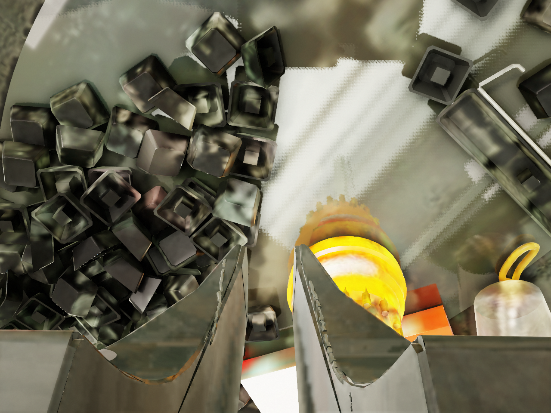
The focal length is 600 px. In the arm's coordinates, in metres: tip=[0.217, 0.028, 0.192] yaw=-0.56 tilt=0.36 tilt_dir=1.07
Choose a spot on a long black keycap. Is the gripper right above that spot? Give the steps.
Long black keycap: at (530, 190)
Where the gripper would land: (281, 95)
Error right in the picture ≈ 0.100 m
Error up in the picture ≈ -0.035 m
Picture right, in the arm's axes = (cos(yaw), sin(yaw)) = (cos(-0.56), sin(-0.56)) = (0.847, -0.531)
Picture up, in the arm's axes = (-sin(yaw), cos(yaw)) = (0.531, 0.847)
Move = error right × picture right + error up × picture up = 0.100 × (0.847, -0.531) + (-0.035) × (0.531, 0.847) = (0.066, -0.083) m
Goal = tip + move = (0.217, 0.028) + (0.066, -0.083) = (0.283, -0.055) m
Distance to move = √(0.066² + (-0.083)²) = 0.106 m
Lined up (within 0.02 m)? 0.106 ≥ 0.02, so no
